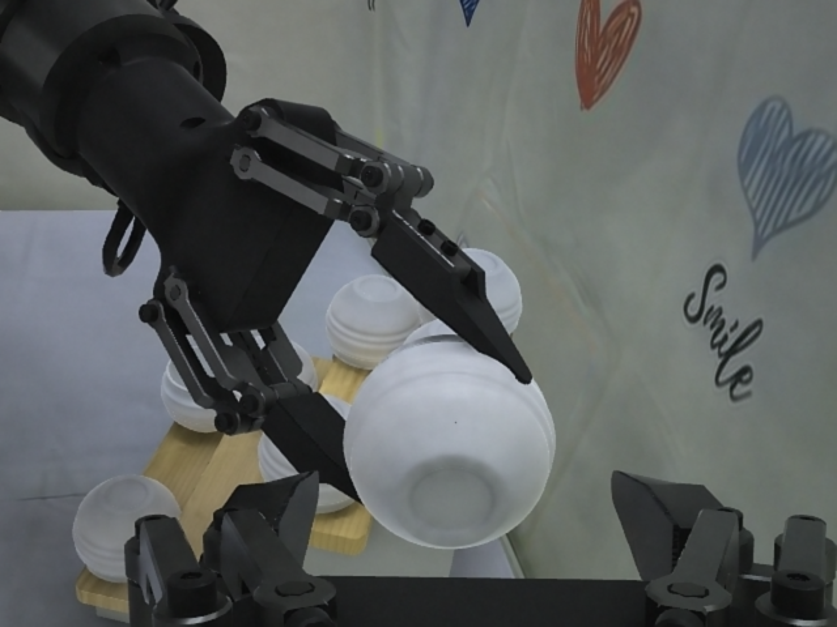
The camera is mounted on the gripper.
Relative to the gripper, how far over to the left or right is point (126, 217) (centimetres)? left: 12
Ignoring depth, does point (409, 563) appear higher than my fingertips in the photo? no
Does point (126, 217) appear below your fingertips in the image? no
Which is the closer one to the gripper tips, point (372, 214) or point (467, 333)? point (467, 333)
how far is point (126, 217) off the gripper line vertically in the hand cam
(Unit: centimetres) up: 6
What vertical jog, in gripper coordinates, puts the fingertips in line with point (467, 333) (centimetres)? up: 3
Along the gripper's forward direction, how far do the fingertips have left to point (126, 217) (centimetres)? 11
